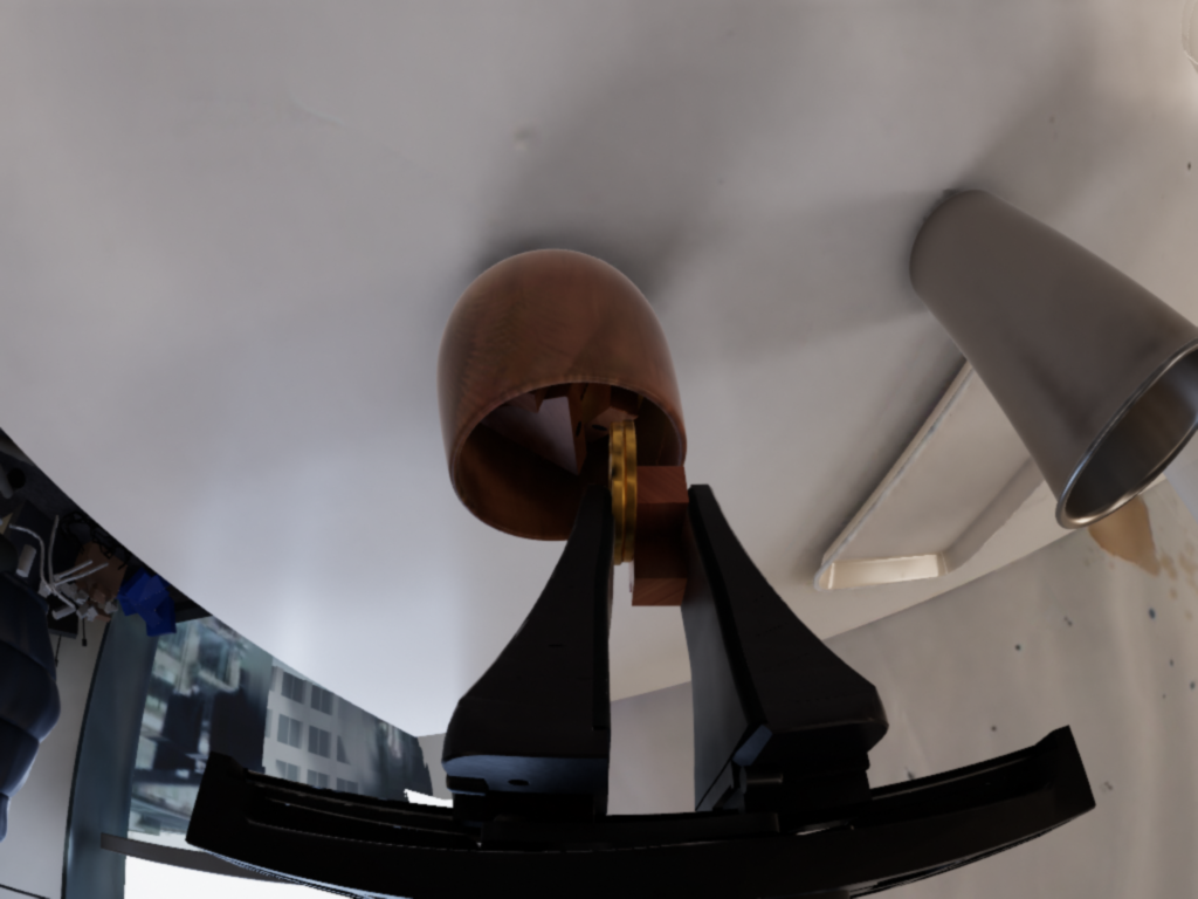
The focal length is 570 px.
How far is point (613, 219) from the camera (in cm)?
18.7
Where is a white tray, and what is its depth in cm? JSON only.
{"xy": [943, 475], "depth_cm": 33.5}
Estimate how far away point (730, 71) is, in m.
0.15
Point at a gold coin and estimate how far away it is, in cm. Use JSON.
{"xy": [628, 452], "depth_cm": 12.4}
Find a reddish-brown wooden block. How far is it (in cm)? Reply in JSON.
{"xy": [656, 557], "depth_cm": 12.8}
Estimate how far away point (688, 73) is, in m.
0.15
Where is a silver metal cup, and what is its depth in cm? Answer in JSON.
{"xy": [1074, 381], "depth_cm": 12.8}
